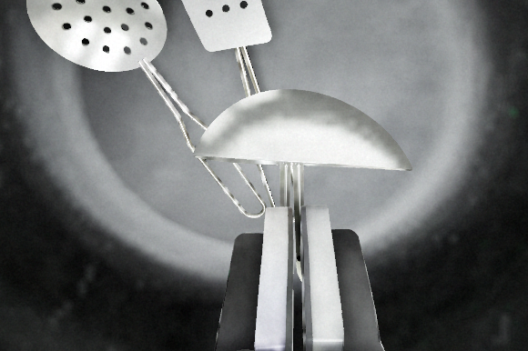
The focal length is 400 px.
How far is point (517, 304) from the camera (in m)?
0.16
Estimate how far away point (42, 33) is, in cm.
16.0
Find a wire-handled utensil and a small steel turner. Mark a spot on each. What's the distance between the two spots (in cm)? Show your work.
Wire-handled utensil: pixel (53, 21), depth ≈ 15.9 cm
Small steel turner: pixel (250, 26), depth ≈ 16.6 cm
Offset in the image plane ≈ 7.8 cm
Depth offset = 16.6 − 15.9 = 0.7 cm
Distance = √(offset in the image plane² + depth offset²) = √(7.8² + 0.7²) = 7.8 cm
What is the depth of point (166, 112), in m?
0.19
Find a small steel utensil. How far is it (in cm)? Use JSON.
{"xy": [304, 115], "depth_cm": 5.7}
